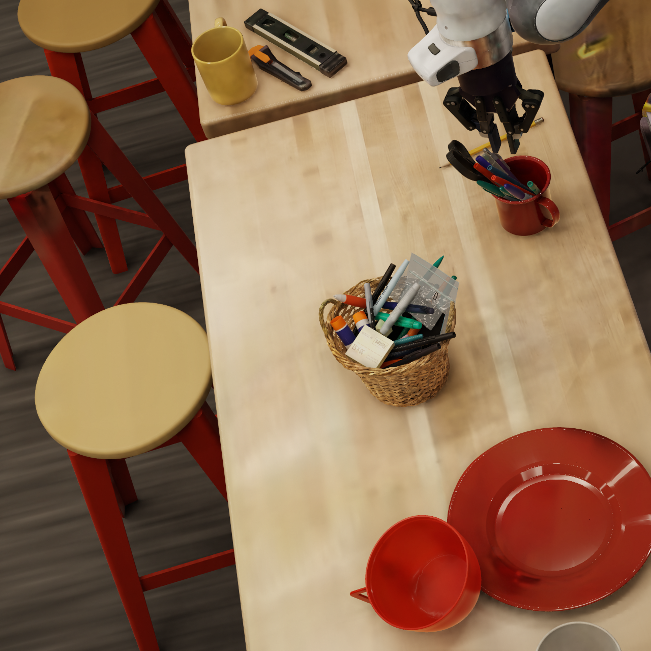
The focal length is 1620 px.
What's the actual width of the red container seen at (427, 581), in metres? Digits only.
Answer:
0.14
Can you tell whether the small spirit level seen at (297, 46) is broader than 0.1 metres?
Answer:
no
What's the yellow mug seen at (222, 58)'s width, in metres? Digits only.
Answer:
0.08
